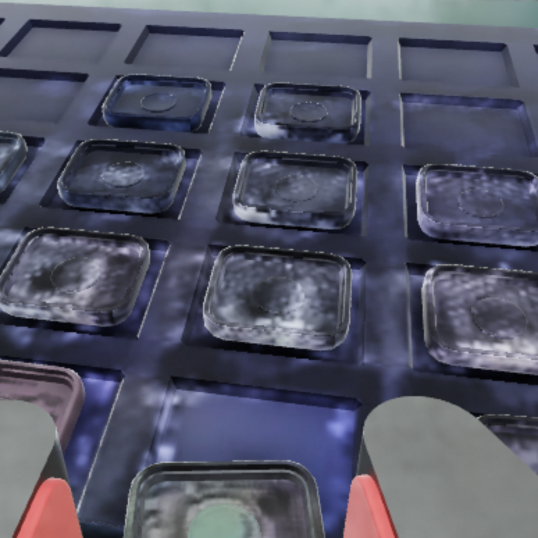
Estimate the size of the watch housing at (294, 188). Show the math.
Real size ≈ 4.7 cm
Edge pixels: (236, 184), (355, 194)
Size in the image = √((355 − 236)² + (194 − 184)²) = 119 px
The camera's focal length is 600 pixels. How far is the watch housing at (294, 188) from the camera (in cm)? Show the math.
Depth = focal length × real size / size in the image = 600 × 4.7 / 119 = 23.7 cm
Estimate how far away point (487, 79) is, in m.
0.314
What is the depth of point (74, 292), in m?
0.210
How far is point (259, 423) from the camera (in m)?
0.180
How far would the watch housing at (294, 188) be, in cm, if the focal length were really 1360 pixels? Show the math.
Depth = focal length × real size / size in the image = 1360 × 4.7 / 119 = 53.7 cm
